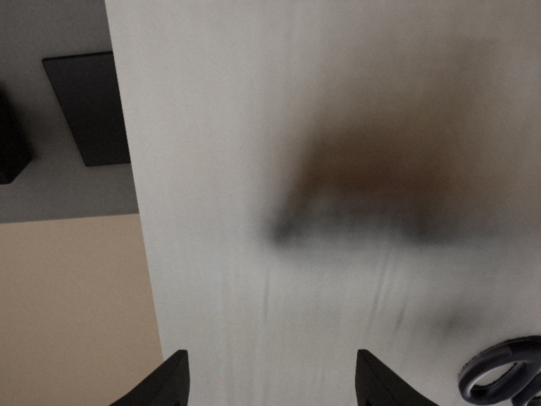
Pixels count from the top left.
(1) Required end-effector translation to the black handled scissors @ (527, 371)? Reply in plain English.
Solution: Along the gripper's own axes, the black handled scissors @ (527, 371) are offset from the fingertips by 126 millimeters right, 56 millimeters down and 59 millimeters forward.
(2) From the jaws, how far left or right is pixel (174, 275)? Reply in plain English.
Solution: The off-center distance of pixel (174, 275) from the gripper centerline is 43 millimeters left.
(3) Gripper needs to face pixel (260, 134). What's the shift across and up/down? Reply in plain English.
Solution: The horizontal and vertical correction to target pixel (260, 134) is 4 millimeters left and 66 millimeters up.
(4) wrist cam says up or down from the gripper axis for pixel (140, 63)? Reply in plain English.
Solution: Per the wrist feed, pointing the jaws at pixel (140, 63) needs a move up.
(5) Would the hand remain short of pixel (174, 275) following a 95 millimeters forward move along its axis?
Solution: no
(6) Along the tool's pointing axis, how far past the tip is pixel (140, 63)? Reply in plain English.
Solution: Pixel (140, 63) lies ahead of the gripper tips, along the gripper axis, by 31 millimeters.
(7) Compute the distance along the gripper's forward axis from the finger tips to pixel (260, 134). Reply in plain English.
Solution: The forward offset of pixel (260, 134) from the gripper's fingertips along the tool axis is 37 millimeters.
